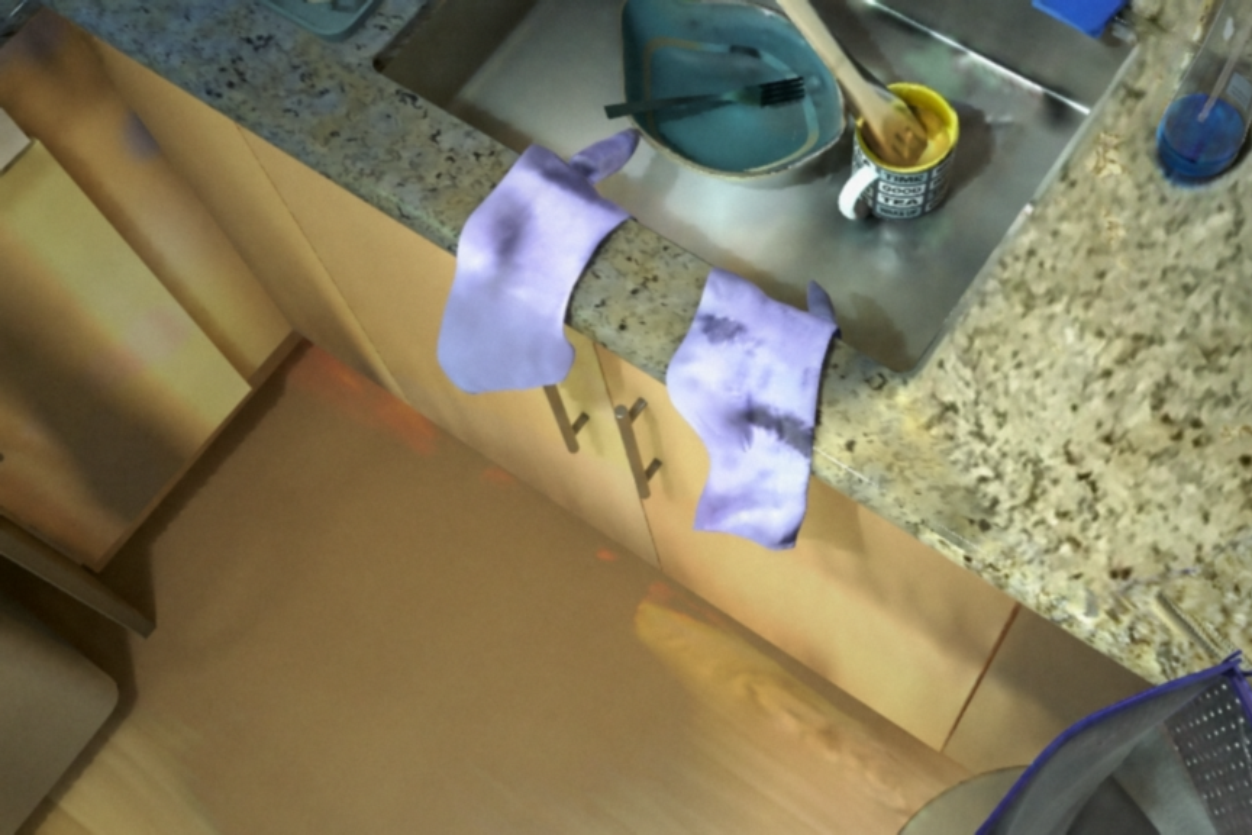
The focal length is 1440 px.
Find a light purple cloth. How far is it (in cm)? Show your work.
Location: (768, 358)
Endpoints: (717, 531), (766, 294)
Size in pixels = sqrt((766 - 717)^2 + (531 - 294)^2) = 242 px
True size ≈ 17.9 cm
Depth = focal length * true size / size in pixels = 1440 * 17.9 / 242 = 106.5 cm
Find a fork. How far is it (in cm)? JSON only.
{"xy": [746, 92], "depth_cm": 127.4}
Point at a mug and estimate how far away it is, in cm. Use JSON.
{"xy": [906, 193], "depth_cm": 119.4}
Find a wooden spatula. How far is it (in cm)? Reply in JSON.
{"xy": [900, 150], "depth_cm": 118.2}
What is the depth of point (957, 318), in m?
1.050
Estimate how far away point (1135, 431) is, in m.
1.010
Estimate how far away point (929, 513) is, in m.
0.993
